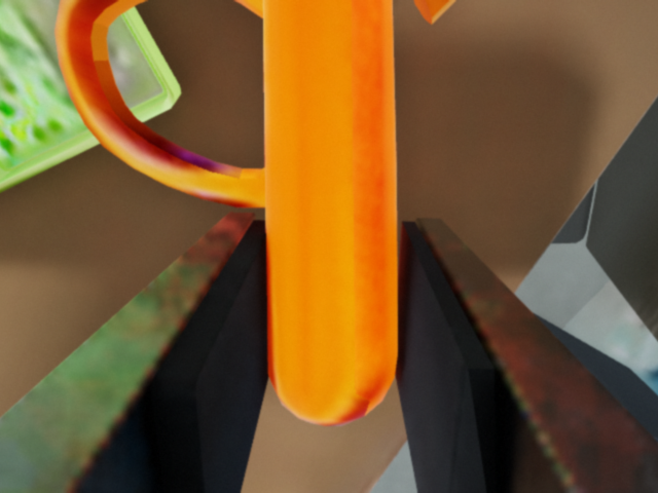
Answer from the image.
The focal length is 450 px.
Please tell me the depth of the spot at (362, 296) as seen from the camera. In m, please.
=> Close to 0.058 meters.
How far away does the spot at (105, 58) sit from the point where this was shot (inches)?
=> Somewhere near 2.4 inches.
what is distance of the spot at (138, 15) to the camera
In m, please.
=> Estimated at 0.091 meters.
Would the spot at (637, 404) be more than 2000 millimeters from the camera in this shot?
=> no
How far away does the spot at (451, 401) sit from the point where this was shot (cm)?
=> Approximately 3.7 centimeters.
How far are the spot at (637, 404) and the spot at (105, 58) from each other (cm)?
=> About 93.0 centimeters.
